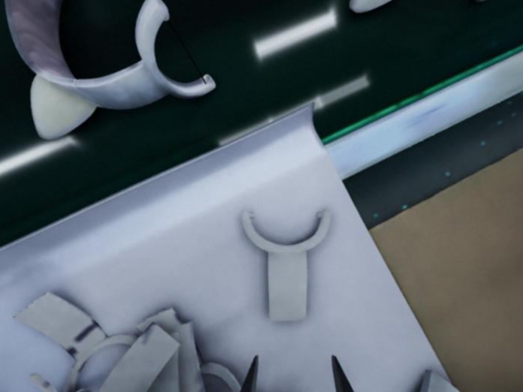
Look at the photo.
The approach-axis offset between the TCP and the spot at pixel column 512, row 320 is 6 centimetres.
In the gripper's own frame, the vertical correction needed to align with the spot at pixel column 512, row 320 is 4 centimetres down.
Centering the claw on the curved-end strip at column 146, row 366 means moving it 10 centimetres left and 4 centimetres down.
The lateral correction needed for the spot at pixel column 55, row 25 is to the left.
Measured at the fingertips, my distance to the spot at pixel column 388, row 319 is 11 centimetres.
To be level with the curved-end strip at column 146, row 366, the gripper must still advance 2 centimetres.
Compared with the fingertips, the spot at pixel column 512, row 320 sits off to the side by 19 centimetres right.
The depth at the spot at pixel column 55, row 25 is 18 centimetres.
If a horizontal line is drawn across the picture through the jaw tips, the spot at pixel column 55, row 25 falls above it.
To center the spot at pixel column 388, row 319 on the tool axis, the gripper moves 8 centimetres right and 4 centimetres down.
